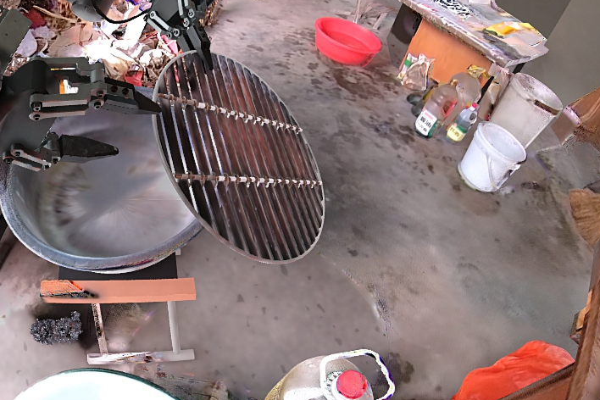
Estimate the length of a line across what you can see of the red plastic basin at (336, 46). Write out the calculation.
Actual size ≈ 32.8 cm
Edge pixels: (315, 28), (372, 57)
Size in pixels = √((372 - 315)² + (57 - 28)²) = 64 px
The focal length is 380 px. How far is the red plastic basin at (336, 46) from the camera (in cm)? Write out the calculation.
Distance = focal length × actual size / size in pixels = 380 × 32.8 / 64 = 194.7 cm
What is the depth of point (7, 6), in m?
1.06
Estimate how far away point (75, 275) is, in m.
0.46
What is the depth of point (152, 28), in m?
1.46
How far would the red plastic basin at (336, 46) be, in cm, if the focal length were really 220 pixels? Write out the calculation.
Distance = focal length × actual size / size in pixels = 220 × 32.8 / 64 = 112.7 cm
